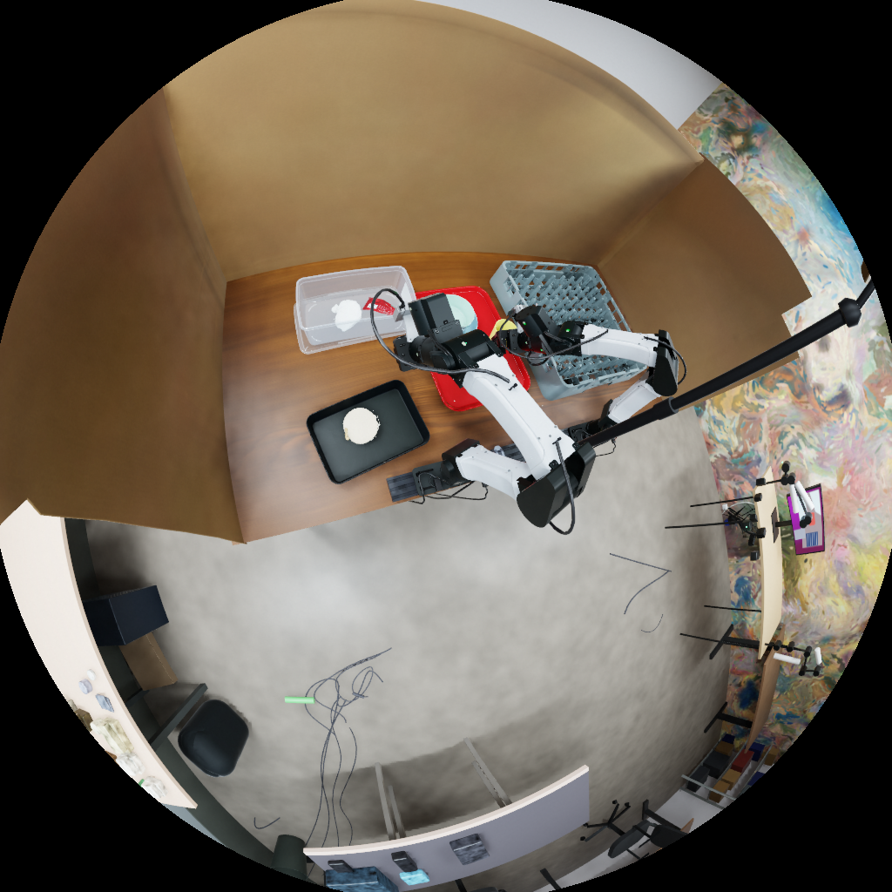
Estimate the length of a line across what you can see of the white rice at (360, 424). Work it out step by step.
Physical size ≈ 8.7 cm
Opposite edges: (352, 410), (370, 440)
Size in pixels = √((370 - 352)² + (440 - 410)²) = 35 px
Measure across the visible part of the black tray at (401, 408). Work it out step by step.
Physical size ≈ 27.3 cm
Opposite edges: (318, 452), (416, 407)
Size in pixels = √((416 - 318)² + (452 - 407)²) = 108 px
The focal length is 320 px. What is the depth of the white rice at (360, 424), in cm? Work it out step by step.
Depth = focal length × physical size / size in pixels = 320 × 8.7 / 35 = 79.5 cm
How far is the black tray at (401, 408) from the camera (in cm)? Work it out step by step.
Depth = focal length × physical size / size in pixels = 320 × 27.3 / 108 = 80.9 cm
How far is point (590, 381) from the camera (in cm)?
90.2
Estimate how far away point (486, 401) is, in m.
0.443
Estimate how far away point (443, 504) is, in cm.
157.6
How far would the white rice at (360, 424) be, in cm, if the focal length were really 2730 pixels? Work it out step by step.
Depth = focal length × physical size / size in pixels = 2730 × 8.7 / 35 = 678.6 cm
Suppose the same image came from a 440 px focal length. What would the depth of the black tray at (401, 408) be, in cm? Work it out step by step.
Depth = focal length × physical size / size in pixels = 440 × 27.3 / 108 = 111.2 cm
